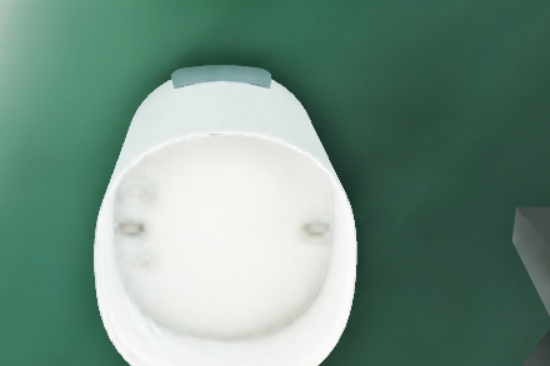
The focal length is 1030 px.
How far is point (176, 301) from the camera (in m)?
0.12
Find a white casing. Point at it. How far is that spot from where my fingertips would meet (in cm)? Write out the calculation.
Where the fingertips would meet: at (241, 313), depth: about 9.2 cm
White casing: at (175, 294), depth: about 12.2 cm
Ahead = object depth - fingertip depth = 12.2 - 9.2 = 3.0 cm
Right of the fingertips: about -0.7 cm
Down from the fingertips: about -0.1 cm
Distance = sqrt(ahead^2 + right^2 + down^2) = sqrt(3.0^2 + (-0.7)^2 + (-0.1)^2) = 3.1 cm
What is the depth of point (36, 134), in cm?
13.9
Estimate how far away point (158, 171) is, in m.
0.12
